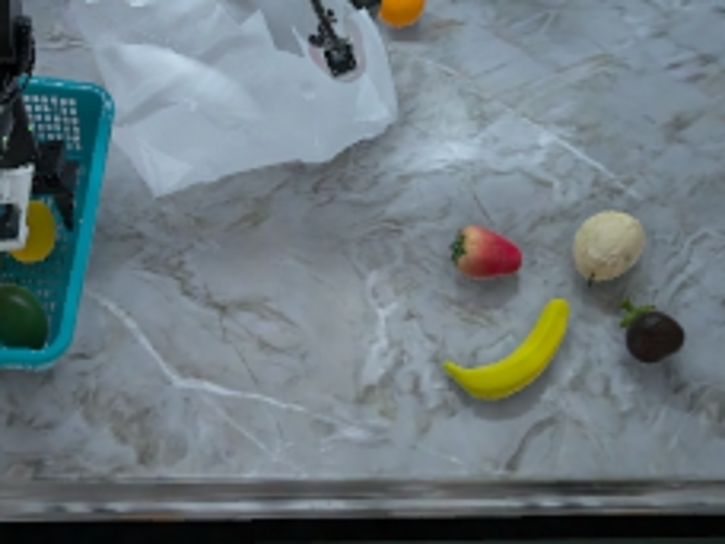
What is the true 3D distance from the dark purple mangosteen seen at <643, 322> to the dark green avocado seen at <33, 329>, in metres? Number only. 0.64
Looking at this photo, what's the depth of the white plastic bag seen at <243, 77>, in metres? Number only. 1.31
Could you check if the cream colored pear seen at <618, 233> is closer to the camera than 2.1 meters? Yep.
